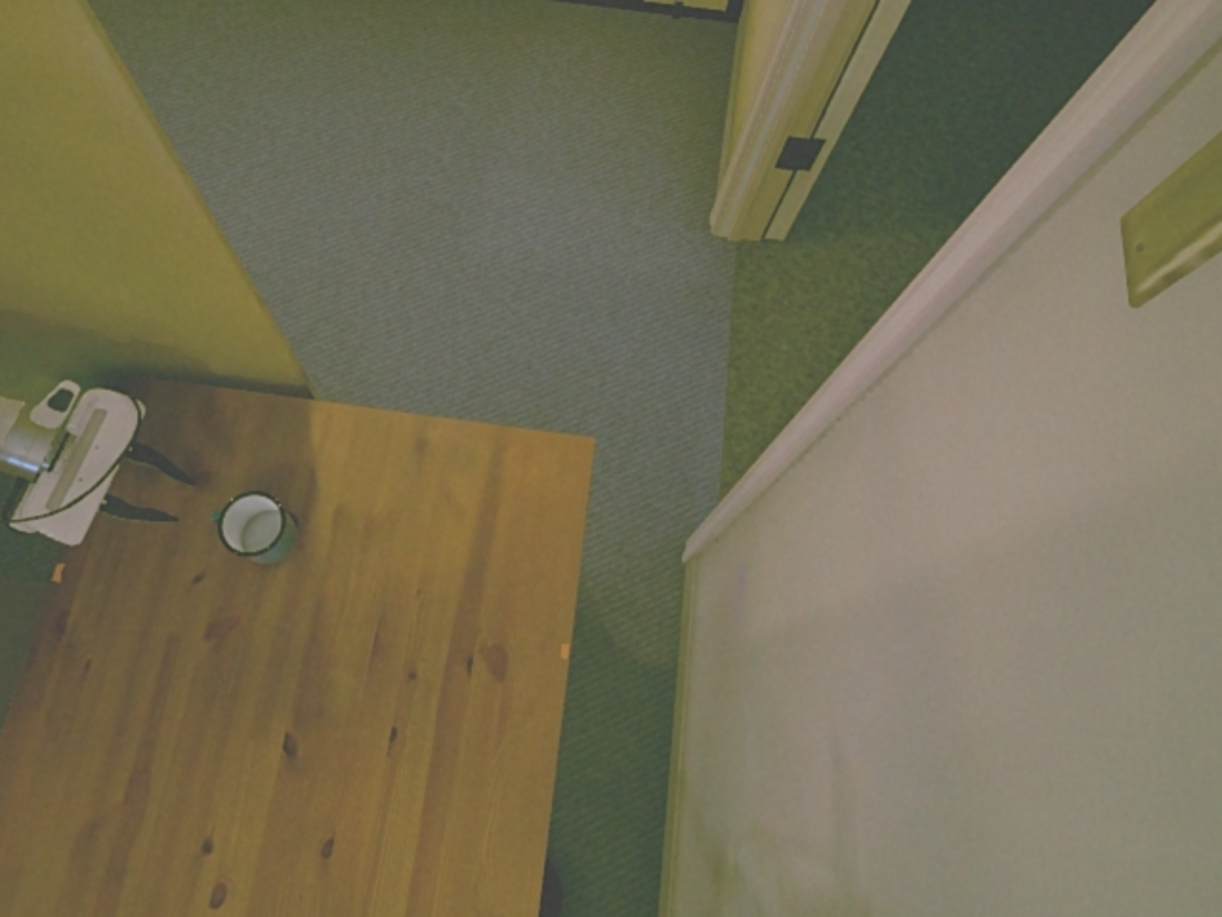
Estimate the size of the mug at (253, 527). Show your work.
True size ≈ 10.7 cm
Opposite edges: (234, 498), (276, 561)
Apparent size = sqrt((276 - 234)^2 + (561 - 498)^2) = 76 px
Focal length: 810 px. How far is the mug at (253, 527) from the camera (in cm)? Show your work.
Depth = focal length * true size / apparent size = 810 * 10.7 / 76 = 114.0 cm
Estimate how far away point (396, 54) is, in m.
2.38
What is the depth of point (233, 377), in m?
1.28
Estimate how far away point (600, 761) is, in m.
1.78
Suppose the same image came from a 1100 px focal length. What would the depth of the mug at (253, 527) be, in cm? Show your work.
Depth = focal length * true size / apparent size = 1100 * 10.7 / 76 = 154.9 cm
